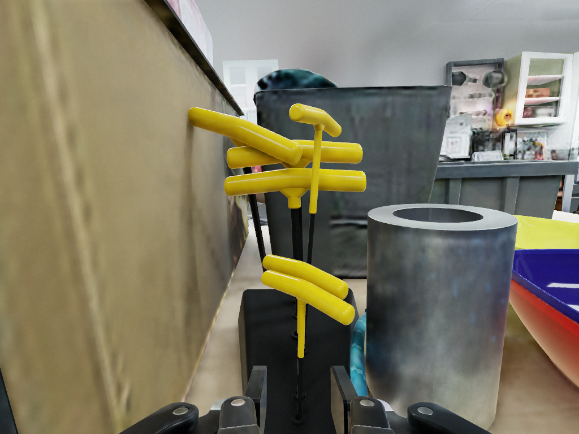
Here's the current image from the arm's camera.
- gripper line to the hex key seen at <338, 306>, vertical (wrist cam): 39 millimeters up
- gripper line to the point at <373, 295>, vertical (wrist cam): 36 millimeters up
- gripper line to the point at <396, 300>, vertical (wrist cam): 35 millimeters up
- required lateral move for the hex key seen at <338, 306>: right
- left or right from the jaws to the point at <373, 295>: right
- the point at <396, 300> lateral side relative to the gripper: right
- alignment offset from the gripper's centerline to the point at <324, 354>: 26 millimeters right, then 18 millimeters down
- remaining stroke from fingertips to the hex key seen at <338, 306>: 5 millimeters
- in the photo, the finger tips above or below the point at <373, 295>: below
